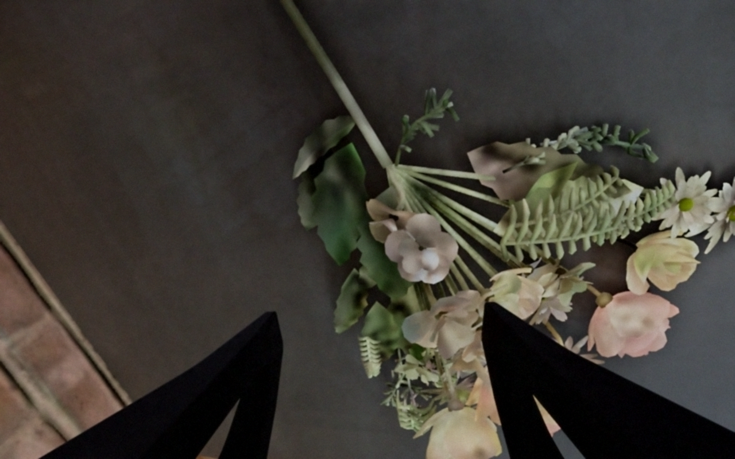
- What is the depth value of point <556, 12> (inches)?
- 6.4 inches.
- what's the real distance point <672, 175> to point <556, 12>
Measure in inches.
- 3.5 inches.
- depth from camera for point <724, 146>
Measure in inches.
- 6.5 inches.
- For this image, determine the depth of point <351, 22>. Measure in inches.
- 7.5 inches.
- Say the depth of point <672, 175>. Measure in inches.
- 6.9 inches.
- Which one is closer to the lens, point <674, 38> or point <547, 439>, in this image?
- Point <547, 439>.
